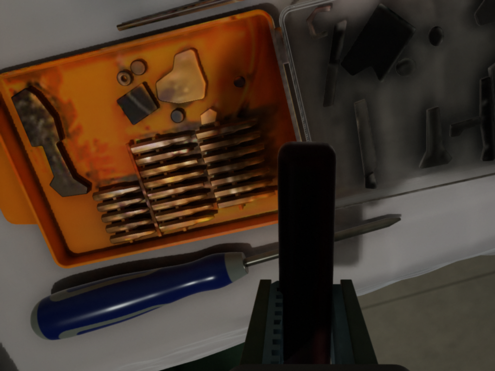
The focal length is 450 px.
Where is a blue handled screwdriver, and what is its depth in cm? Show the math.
Location: (130, 293)
Opposite edges: (149, 269), (160, 307)
Size in pixels = sqrt((160 - 149)**2 + (307 - 269)**2) = 40 px
True size ~ 1.8 cm
Distance = focal length * true size / size in pixels = 450 * 1.8 / 40 = 20.2 cm
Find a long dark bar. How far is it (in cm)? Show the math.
Location: (298, 182)
Opposite edges: (278, 252), (333, 252)
Size in pixels = 333 - 278 = 55 px
True size ~ 1.6 cm
Distance = focal length * true size / size in pixels = 450 * 1.6 / 55 = 13.1 cm
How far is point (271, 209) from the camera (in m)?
0.208
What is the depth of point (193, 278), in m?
0.205
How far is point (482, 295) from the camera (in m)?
1.080
